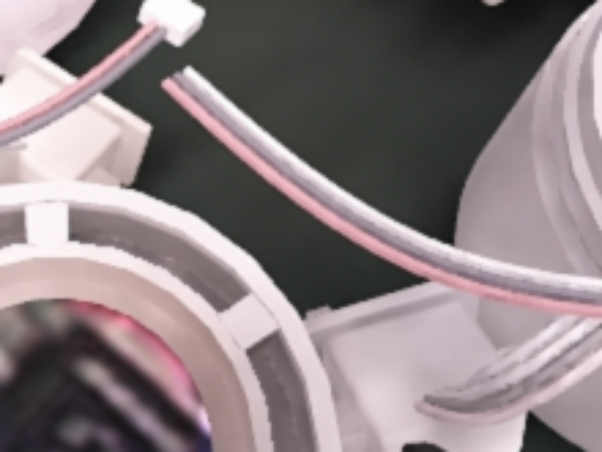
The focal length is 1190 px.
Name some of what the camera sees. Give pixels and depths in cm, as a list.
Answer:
- white cylinder housing [127,390]: 11.0 cm

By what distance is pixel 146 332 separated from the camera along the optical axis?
112 millimetres

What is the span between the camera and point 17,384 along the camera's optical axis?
109 mm

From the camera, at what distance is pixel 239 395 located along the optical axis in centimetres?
11.4

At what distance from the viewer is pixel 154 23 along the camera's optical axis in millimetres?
133

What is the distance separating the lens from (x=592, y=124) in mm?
126

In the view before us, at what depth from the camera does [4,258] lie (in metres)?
0.111

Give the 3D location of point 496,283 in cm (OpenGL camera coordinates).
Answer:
(1.7, -0.5, -11.3)

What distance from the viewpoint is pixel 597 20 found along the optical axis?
134 millimetres

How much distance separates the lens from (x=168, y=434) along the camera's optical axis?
0.110m
